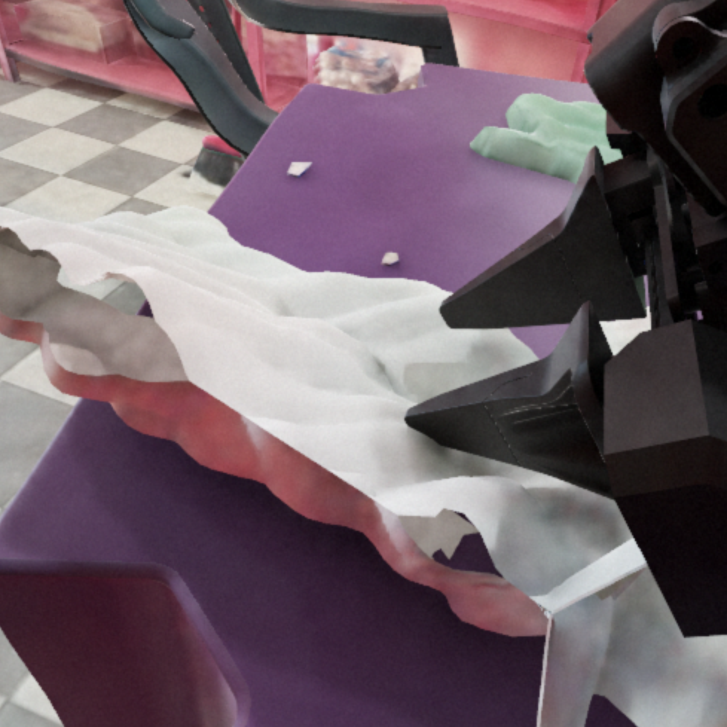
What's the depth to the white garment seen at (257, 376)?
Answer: 21.2 centimetres.
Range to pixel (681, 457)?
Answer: 10.6 centimetres.
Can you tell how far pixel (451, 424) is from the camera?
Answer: 19.3 centimetres.
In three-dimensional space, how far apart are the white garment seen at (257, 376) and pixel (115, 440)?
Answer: 10.6 centimetres.
